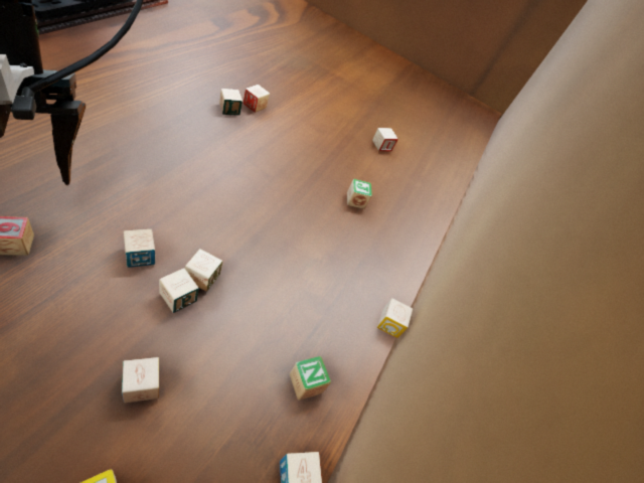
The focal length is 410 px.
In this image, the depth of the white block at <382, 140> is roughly 74 cm.
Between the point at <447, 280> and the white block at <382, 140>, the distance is 36 cm.
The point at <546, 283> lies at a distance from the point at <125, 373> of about 35 cm.
